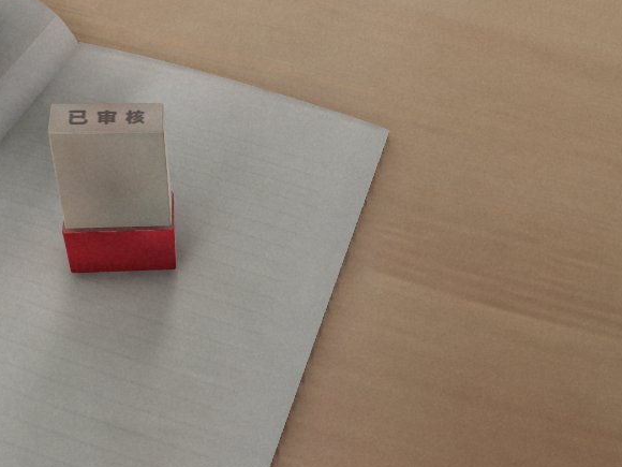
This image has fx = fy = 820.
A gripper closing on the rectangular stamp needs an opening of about 35 mm.
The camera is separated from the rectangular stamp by 272 mm.
